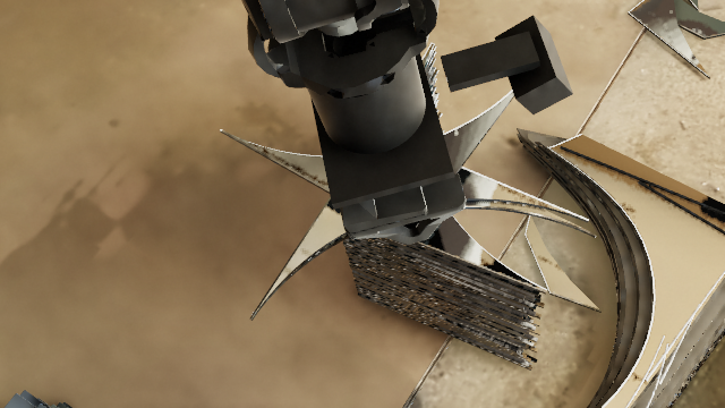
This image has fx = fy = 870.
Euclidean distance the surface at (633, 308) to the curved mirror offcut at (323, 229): 244mm
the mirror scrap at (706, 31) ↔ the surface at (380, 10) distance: 534mm
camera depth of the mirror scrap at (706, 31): 790mm
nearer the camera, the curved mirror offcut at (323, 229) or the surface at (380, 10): the surface at (380, 10)
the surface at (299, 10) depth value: 355mm
